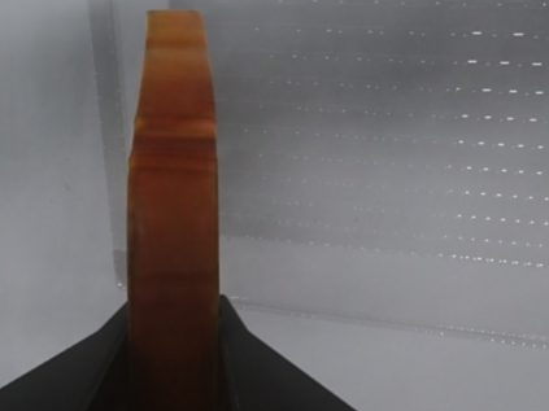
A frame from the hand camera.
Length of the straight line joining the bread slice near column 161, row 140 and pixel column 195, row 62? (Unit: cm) Around 4.8 cm.
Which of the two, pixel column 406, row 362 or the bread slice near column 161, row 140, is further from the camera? Pixel column 406, row 362, by depth.
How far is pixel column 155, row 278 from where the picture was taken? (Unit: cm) The depth is 16.6 cm.
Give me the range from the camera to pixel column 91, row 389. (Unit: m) Approximately 0.139 m.
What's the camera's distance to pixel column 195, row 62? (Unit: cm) I'd say 22.0 cm.
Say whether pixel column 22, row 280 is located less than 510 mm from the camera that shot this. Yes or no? Yes
